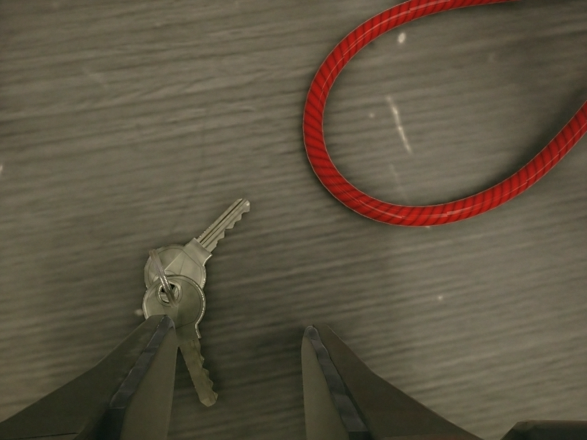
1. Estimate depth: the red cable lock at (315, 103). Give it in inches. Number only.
7
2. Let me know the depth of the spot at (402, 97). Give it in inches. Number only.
7
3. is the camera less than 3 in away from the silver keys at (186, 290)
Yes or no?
No
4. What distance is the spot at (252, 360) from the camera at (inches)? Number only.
6
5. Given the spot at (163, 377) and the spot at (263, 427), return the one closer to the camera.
spot at (163, 377)
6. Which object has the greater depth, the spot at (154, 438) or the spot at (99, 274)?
spot at (99, 274)
